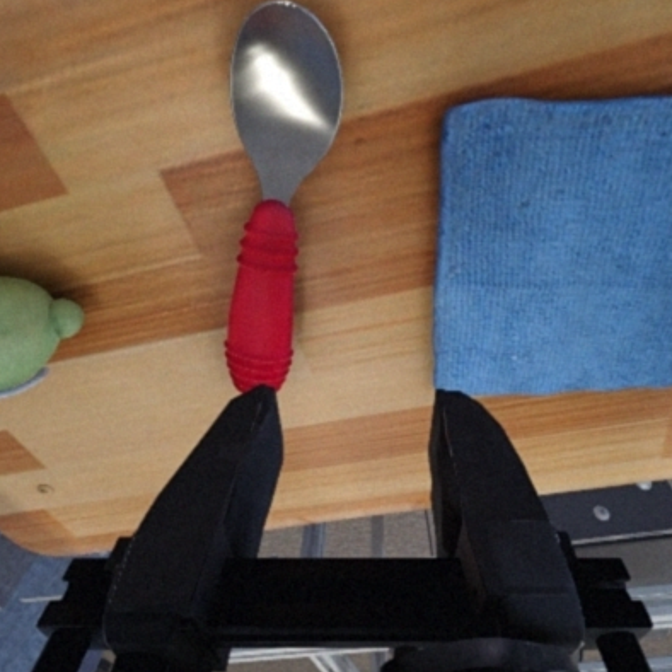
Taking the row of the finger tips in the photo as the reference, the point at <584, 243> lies above it.
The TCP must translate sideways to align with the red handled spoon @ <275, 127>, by 2.3 centimeters to the left.
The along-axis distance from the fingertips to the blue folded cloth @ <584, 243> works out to 4.3 centimeters.
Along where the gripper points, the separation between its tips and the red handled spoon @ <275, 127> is 4.9 centimeters.
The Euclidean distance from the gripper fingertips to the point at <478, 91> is 9.3 centimeters.
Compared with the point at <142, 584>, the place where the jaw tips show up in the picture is higher.
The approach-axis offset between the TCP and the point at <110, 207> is 5.1 centimeters.
